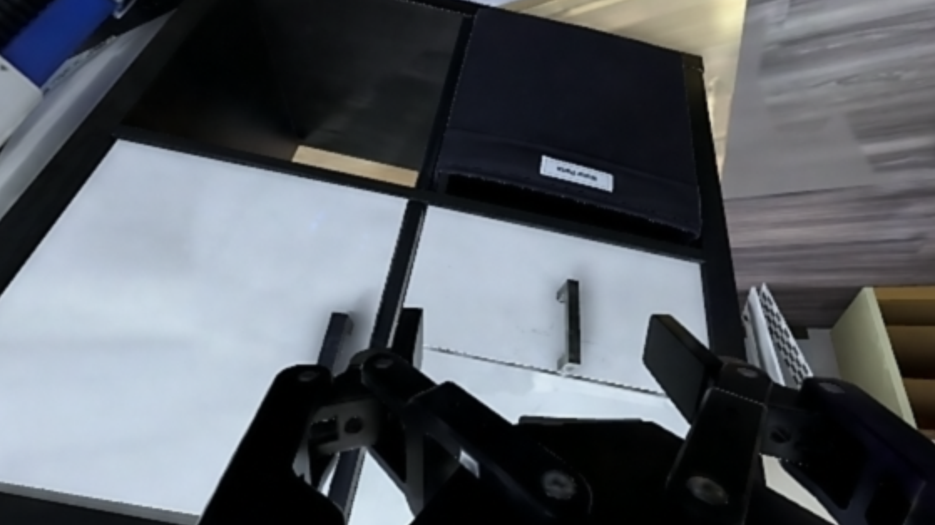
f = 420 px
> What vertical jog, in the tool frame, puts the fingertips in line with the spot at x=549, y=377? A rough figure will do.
16 cm down
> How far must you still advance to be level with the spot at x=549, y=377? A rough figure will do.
20 cm
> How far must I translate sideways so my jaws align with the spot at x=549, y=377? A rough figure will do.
6 cm to the right
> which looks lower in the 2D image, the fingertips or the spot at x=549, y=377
the spot at x=549, y=377
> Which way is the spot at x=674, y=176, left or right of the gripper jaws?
right
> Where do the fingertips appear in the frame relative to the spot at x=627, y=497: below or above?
above
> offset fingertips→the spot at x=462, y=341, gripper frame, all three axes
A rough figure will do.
3 cm to the left, 13 cm down, 22 cm forward
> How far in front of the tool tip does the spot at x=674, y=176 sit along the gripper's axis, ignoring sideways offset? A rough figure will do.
37 cm
